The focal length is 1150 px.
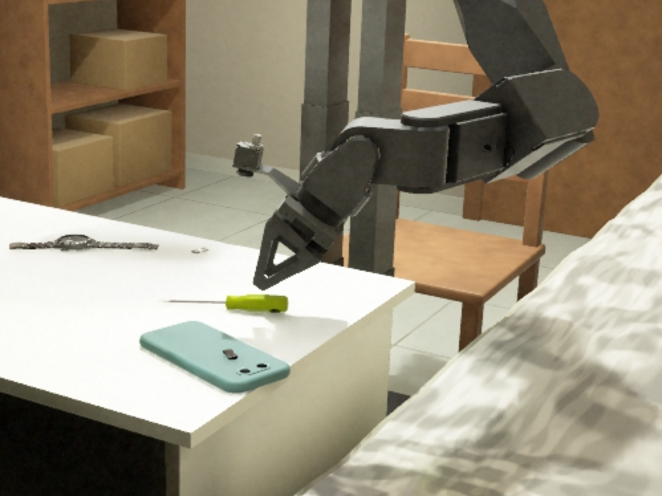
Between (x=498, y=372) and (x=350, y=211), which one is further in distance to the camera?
(x=498, y=372)

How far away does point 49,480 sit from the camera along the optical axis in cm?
112.3

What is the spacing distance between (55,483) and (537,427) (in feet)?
1.686

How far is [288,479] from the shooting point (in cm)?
118.1

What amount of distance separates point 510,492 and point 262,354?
0.899 feet

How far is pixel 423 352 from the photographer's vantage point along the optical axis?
10.117ft

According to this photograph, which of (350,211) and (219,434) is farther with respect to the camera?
(350,211)

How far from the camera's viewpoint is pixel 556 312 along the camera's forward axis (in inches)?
62.79

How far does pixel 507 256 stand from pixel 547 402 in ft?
3.691

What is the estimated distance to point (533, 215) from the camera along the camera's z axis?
2472 mm

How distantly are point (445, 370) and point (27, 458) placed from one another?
51.0 centimetres

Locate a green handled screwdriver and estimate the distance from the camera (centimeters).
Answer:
[269,301], 122.7 centimeters

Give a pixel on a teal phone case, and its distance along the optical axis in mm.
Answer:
(251, 364), 1079 mm

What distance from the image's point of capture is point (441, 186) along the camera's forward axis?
1.167 meters

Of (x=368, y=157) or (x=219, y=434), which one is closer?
(x=219, y=434)

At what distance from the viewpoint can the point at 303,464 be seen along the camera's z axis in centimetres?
120.6

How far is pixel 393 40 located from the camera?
5.683 ft

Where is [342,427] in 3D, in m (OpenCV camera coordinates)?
(0.013, 0.201, 1.282)

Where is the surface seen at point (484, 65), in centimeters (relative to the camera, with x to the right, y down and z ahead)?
(19.2, -22.7, 142.5)
